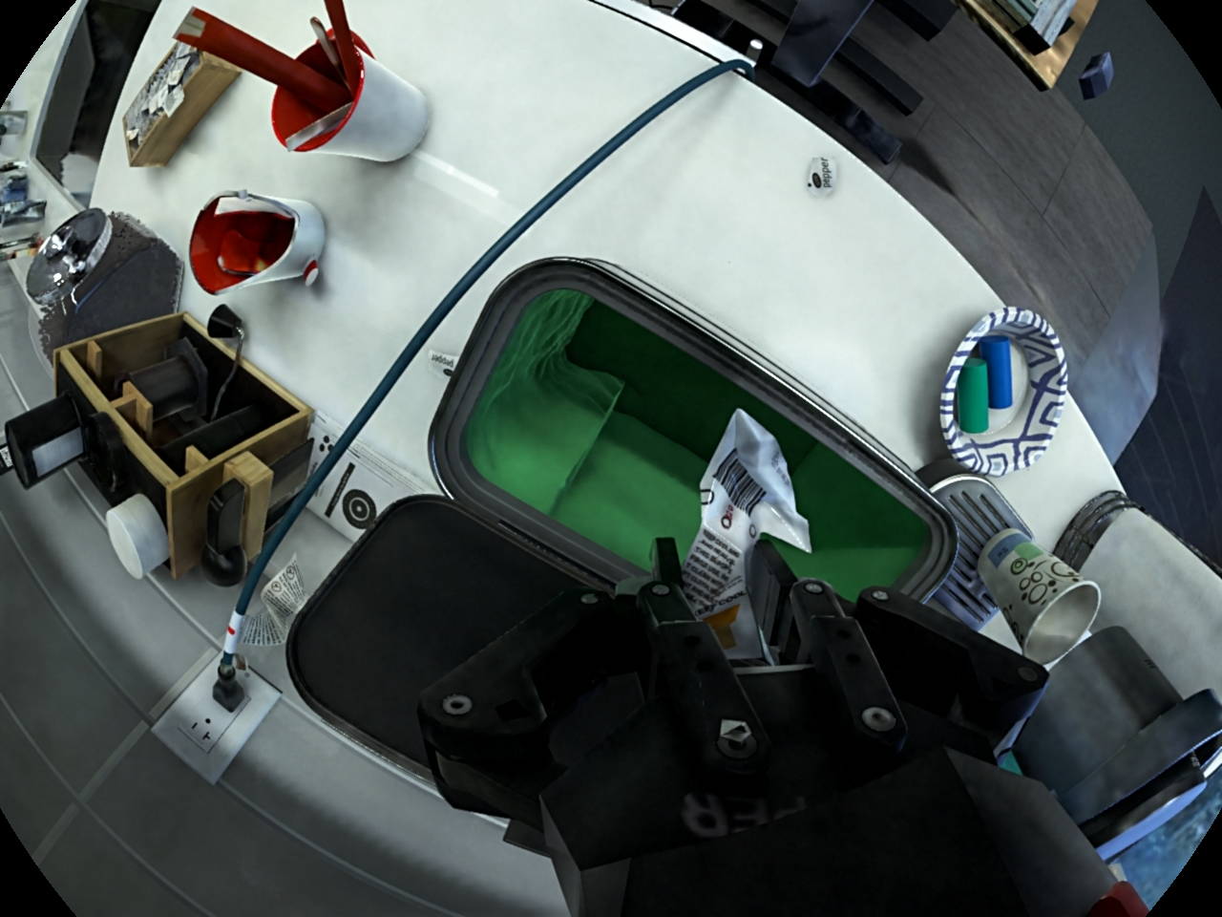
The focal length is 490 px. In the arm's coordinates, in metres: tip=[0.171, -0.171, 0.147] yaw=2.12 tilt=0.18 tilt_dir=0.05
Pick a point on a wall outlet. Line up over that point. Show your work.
Wall outlet: pixel (180, 728)
Going straight down, the gripper lands at: (690, 395)
Error right in the image ≈ -0.369 m
Error up in the image ≈ -0.195 m
Image right, in the arm's axes = (cos(yaw), sin(yaw)) = (cos(2.12), sin(2.12)) = (-0.522, 0.853)
Image up, in the arm's axes = (-sin(yaw), cos(yaw)) = (-0.853, -0.522)
Move = error right × image right + error up × image up = -0.369 × (-0.522, 0.853) + (-0.195) × (-0.853, -0.522) = (0.359, -0.213) m
Target = tip + move = (0.171, -0.171) + (0.359, -0.213) = (0.530, -0.384) m
Distance to move = √(0.359² + (-0.213)²) = 0.417 m
Lined up before the move (within 0.02 m)? 0.417 ≥ 0.02, so no
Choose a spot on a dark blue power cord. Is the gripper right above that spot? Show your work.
Dark blue power cord: pixel (669, 101)
Going straight down, the gripper lands at: (690, 395)
Error right in the image ≈ -0.024 m
Error up in the image ≈ 0.223 m
Image right, in the arm's axes = (cos(yaw), sin(yaw)) = (cos(2.12), sin(2.12)) = (-0.522, 0.853)
Image up, in the arm's axes = (-sin(yaw), cos(yaw)) = (-0.853, -0.522)
Move = error right × image right + error up × image up = -0.024 × (-0.522, 0.853) + 0.223 × (-0.853, -0.522) = (-0.178, -0.137) m
Target = tip + move = (0.171, -0.171) + (-0.178, -0.137) = (-0.007, -0.308) m
Distance to move = √((-0.178)² + (-0.137)²) = 0.225 m
Lined up (within 0.02 m)? 0.225 ≥ 0.02, so no
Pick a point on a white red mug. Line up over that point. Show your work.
White red mug: pixel (393, 115)
Going straight down, the gripper lands at: (690, 395)
Error right in the image ≈ -0.227 m
Error up in the image ≈ 0.230 m
Image right, in the arm's axes = (cos(yaw), sin(yaw)) = (cos(2.12), sin(2.12)) = (-0.522, 0.853)
Image up, in the arm's axes = (-sin(yaw), cos(yaw)) = (-0.853, -0.522)
Move = error right × image right + error up × image up = -0.227 × (-0.522, 0.853) + 0.230 × (-0.853, -0.522) = (-0.078, -0.314) m
Target = tip + move = (0.171, -0.171) + (-0.078, -0.314) = (0.093, -0.485) m
Distance to move = √((-0.078)² + (-0.314)²) = 0.324 m
Lined up before the move (within 0.02 m)? 0.324 ≥ 0.02, so no
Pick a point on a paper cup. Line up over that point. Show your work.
Paper cup: pixel (1023, 567)
Going straight down, the gripper lands at: (690, 395)
Error right in the image ≈ 0.302 m
Error up in the image ≈ -0.095 m
Image right, in the arm's axes = (cos(yaw), sin(yaw)) = (cos(2.12), sin(2.12)) = (-0.522, 0.853)
Image up, in the arm's axes = (-sin(yaw), cos(yaw)) = (-0.853, -0.522)
Move = error right × image right + error up × image up = 0.302 × (-0.522, 0.853) + (-0.095) × (-0.853, -0.522) = (-0.077, 0.307) m
Target = tip + move = (0.171, -0.171) + (-0.077, 0.307) = (0.094, 0.136) m
Distance to move = √((-0.077)² + 0.307²) = 0.317 m
Lined up before the move (within 0.02 m)? 0.317 ≥ 0.02, so no
